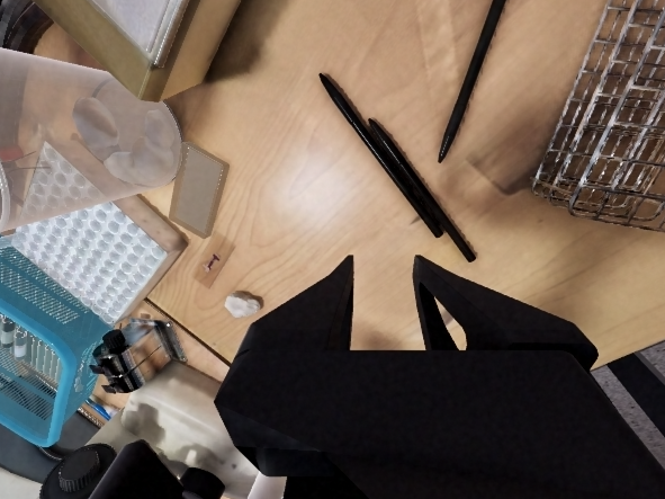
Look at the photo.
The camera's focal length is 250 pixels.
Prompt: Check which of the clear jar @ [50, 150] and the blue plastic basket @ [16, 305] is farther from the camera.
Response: The blue plastic basket

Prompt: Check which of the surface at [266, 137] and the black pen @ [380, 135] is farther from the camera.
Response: The surface at [266, 137]

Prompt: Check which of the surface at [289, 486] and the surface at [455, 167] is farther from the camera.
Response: The surface at [455, 167]

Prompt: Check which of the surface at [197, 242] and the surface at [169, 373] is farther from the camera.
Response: The surface at [169, 373]

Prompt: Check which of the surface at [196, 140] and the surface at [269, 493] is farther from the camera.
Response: The surface at [196, 140]

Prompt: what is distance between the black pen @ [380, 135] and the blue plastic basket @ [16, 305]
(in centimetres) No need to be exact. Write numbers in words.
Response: Forty-two centimetres

